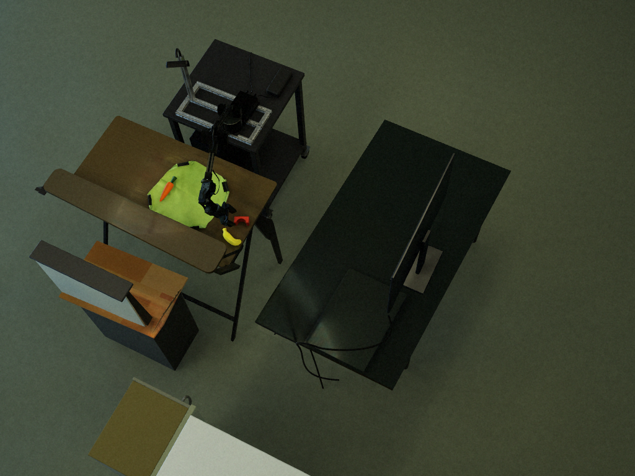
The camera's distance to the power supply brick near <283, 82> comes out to 346 cm.
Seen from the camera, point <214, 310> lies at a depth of 366 cm.
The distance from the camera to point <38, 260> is 286 cm.
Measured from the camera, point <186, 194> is 324 cm away.
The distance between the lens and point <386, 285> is 310 cm.
